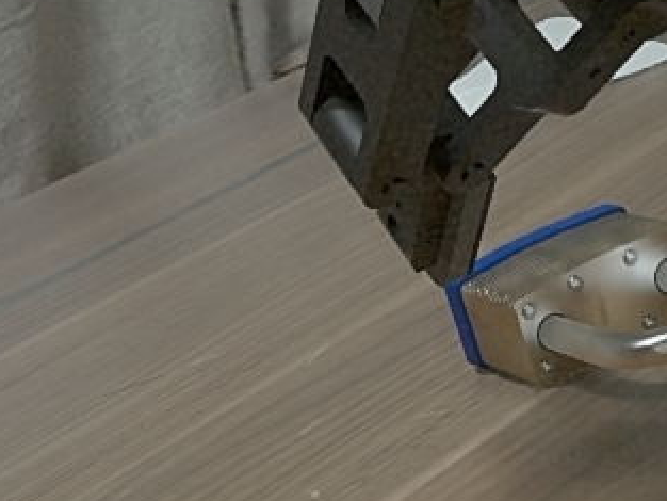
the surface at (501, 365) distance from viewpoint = 16 inches
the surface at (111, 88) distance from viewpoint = 43 inches
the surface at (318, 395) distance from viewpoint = 17 inches
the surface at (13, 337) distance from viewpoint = 25 inches
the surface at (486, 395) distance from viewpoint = 15 inches
